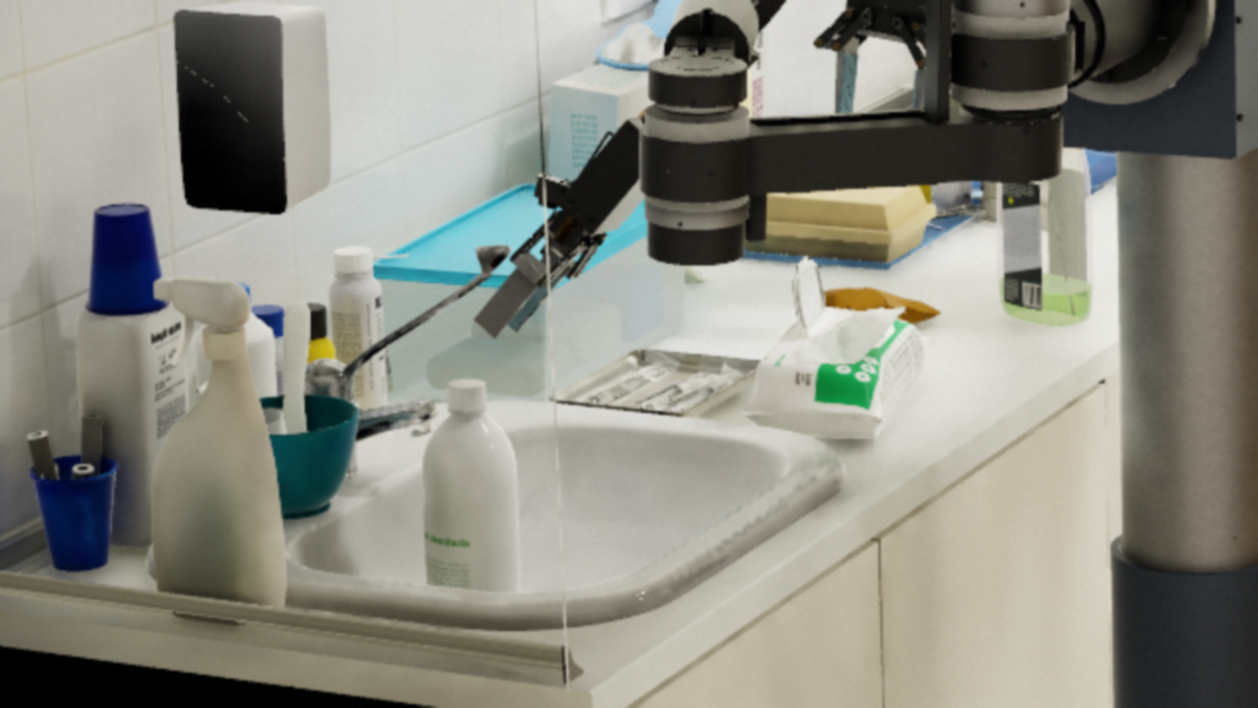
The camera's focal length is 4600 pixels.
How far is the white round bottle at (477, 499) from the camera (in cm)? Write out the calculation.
Actual span ≈ 8.1 cm
Edges: (422, 501), (518, 499)
Span in pixels = √((518 − 422)² + (501 − 499)²) = 96 px
Distance = focal length × actual span ÷ span in pixels = 4600 × 8.1 ÷ 96 = 388.1 cm
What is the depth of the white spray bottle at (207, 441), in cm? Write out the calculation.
Actual span ≈ 8.8 cm
Edges: (163, 441), (270, 441)
Span in pixels = 270 − 163 = 107 px
Distance = focal length × actual span ÷ span in pixels = 4600 × 8.8 ÷ 107 = 378.3 cm
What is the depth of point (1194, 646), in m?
3.89
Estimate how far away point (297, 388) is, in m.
3.95
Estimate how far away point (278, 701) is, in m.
3.65
